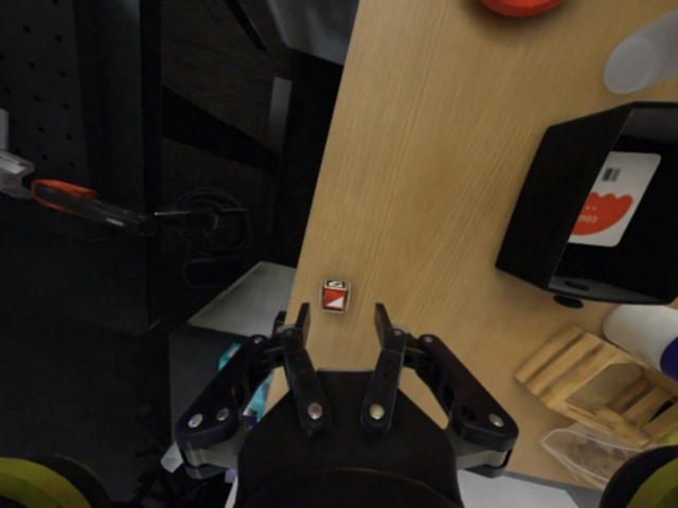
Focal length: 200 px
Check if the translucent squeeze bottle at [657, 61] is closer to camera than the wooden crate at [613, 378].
Yes
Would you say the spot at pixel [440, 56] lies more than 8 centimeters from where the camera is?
Yes
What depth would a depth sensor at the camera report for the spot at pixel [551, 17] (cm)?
18.8 centimeters
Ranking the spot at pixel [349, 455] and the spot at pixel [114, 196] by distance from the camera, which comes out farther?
The spot at pixel [114, 196]
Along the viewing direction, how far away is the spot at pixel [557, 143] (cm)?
19.9 centimeters
